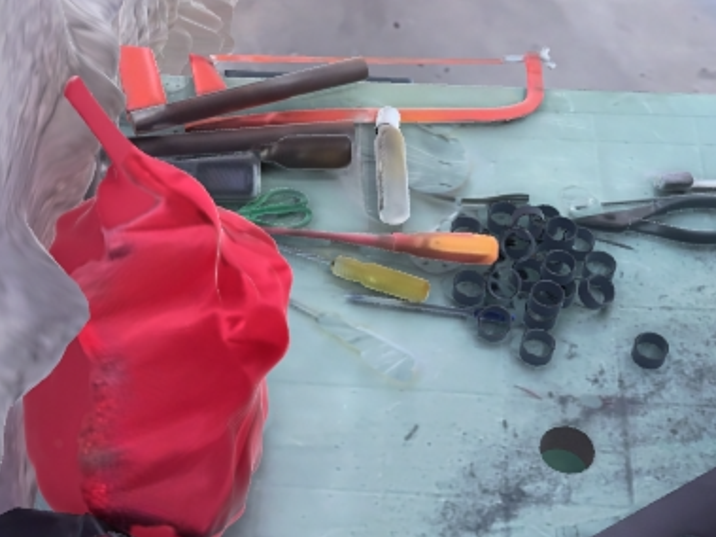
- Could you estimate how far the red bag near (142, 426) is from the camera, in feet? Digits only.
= 3.1
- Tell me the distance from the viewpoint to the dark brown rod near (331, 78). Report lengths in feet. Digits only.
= 4.5
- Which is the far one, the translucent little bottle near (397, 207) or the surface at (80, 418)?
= translucent little bottle near (397, 207)
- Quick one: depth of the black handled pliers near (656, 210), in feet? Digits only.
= 4.3
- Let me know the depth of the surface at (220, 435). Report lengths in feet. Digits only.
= 3.2
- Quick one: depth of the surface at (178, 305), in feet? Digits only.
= 3.1
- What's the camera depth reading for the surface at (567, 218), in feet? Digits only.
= 4.2
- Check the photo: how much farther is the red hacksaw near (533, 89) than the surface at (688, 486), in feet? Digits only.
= 0.9
